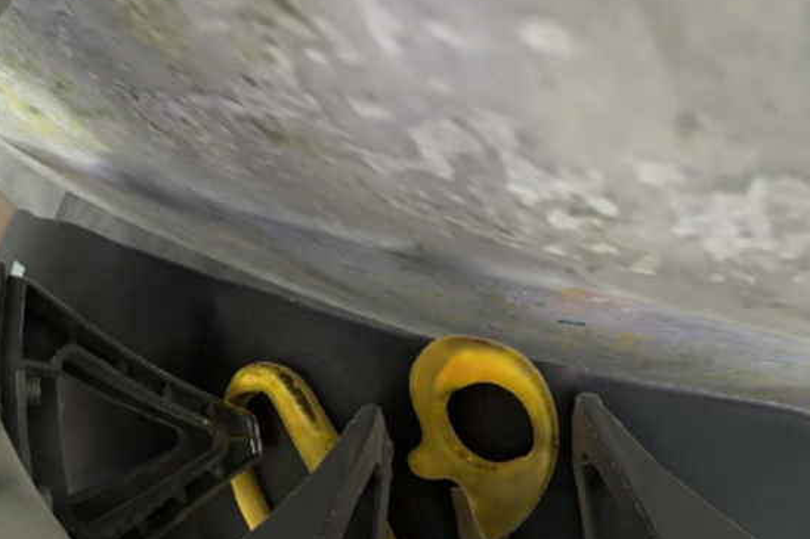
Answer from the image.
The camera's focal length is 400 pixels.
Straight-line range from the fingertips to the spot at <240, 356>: 8.2cm.
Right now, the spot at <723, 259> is 7.2cm from the gripper tips.
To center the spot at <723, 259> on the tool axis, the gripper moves 5.9cm right and 4.1cm up.
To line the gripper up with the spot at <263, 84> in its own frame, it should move 4.6cm left and 7.9cm up.
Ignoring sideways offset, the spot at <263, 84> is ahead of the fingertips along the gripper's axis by 1.9cm.
